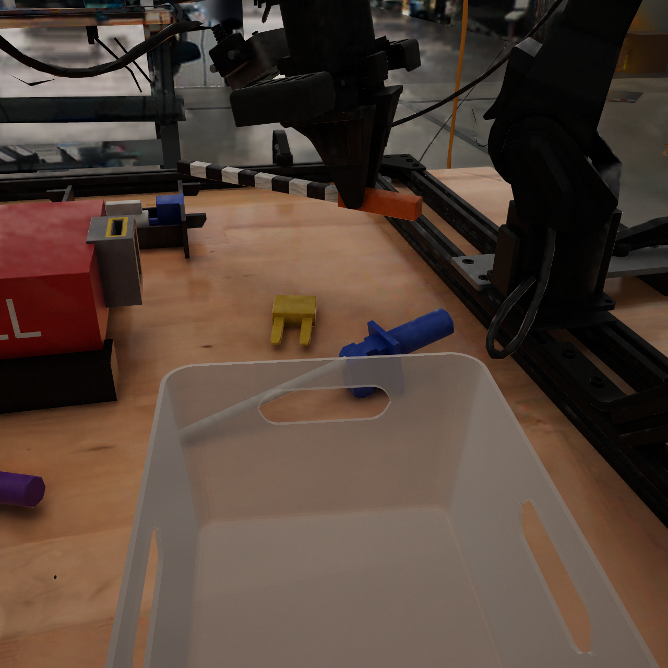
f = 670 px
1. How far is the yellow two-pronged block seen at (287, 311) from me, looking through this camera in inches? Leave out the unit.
18.2
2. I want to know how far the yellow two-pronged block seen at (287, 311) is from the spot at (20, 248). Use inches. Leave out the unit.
6.7
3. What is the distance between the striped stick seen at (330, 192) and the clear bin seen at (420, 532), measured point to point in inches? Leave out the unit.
10.6
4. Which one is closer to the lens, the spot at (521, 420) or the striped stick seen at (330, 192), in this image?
spot at (521, 420)
